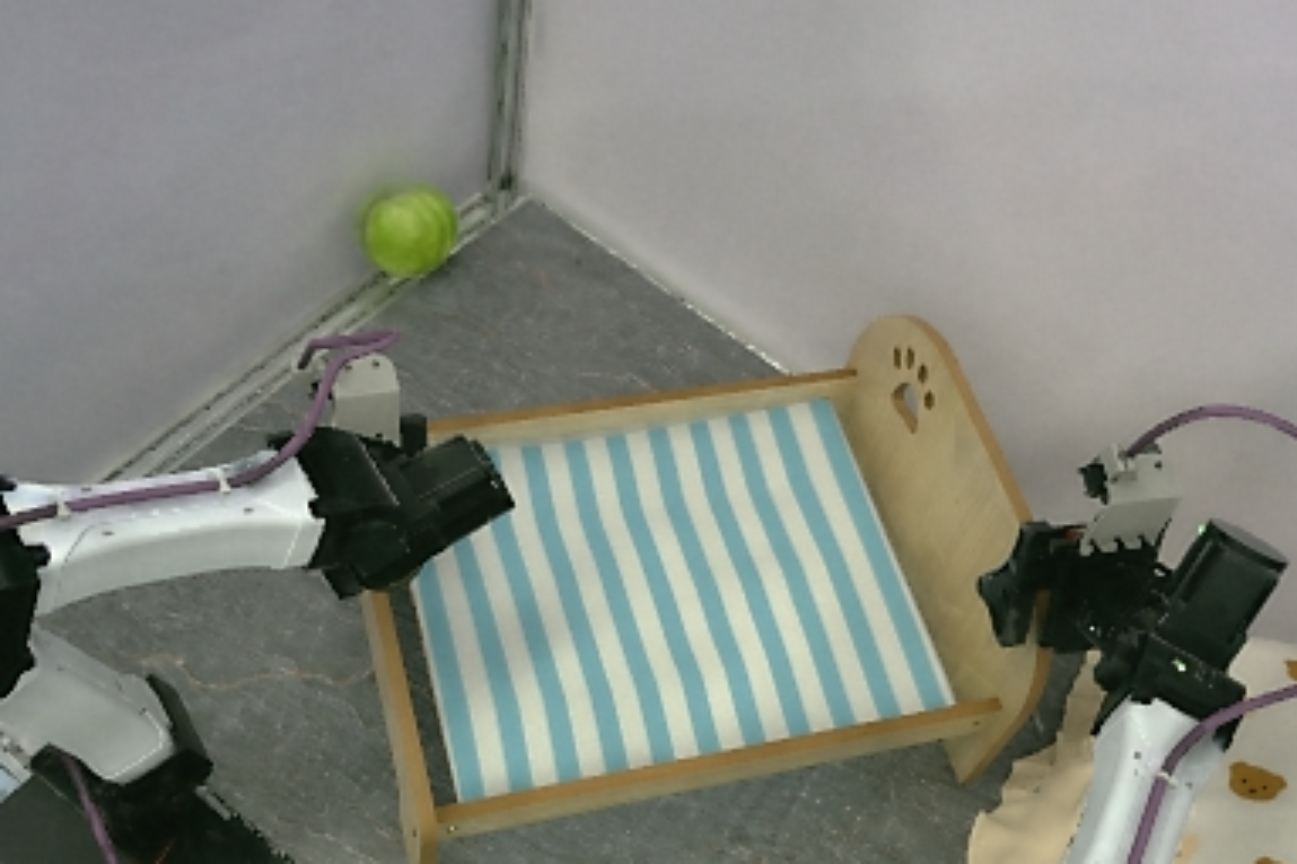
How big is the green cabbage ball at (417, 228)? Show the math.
Actual size: about 10.4 cm
Endpoints: (352, 228), (457, 228)
Apparent size = 457 - 352 = 105 px
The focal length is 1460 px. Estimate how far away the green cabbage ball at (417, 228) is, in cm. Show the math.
Depth = focal length * actual size / apparent size = 1460 * 10.4 / 105 = 144.6 cm
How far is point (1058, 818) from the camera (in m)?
1.196
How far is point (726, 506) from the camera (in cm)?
130.4
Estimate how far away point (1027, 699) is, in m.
1.155
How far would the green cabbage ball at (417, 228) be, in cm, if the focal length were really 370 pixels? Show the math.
Depth = focal length * actual size / apparent size = 370 * 10.4 / 105 = 36.6 cm
